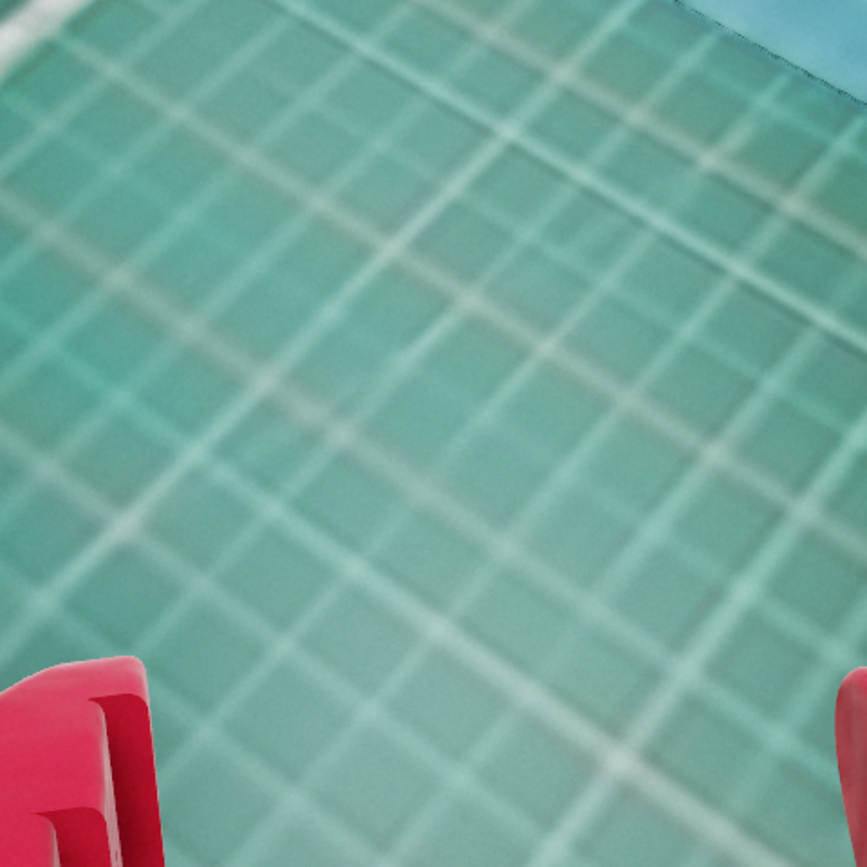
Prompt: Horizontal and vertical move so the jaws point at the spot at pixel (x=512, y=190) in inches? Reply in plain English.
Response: Move the gripper 0.0 inches left and 0.2 inches up.

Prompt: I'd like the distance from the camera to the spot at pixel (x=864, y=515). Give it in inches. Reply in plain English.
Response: That's 5.7 inches.

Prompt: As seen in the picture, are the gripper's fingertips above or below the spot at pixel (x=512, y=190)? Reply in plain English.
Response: The gripper's fingertips appear below the spot at pixel (x=512, y=190) in the picture.

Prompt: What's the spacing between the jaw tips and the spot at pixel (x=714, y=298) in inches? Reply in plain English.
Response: It measures 3.2 inches.

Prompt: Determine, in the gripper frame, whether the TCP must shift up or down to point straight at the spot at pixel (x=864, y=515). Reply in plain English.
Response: For pointing at the spot at pixel (x=864, y=515), the required vertical shift in the end effector's frame is down.

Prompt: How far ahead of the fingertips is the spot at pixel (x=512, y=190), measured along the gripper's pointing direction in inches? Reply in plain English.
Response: About 3.5 inches, forward only.

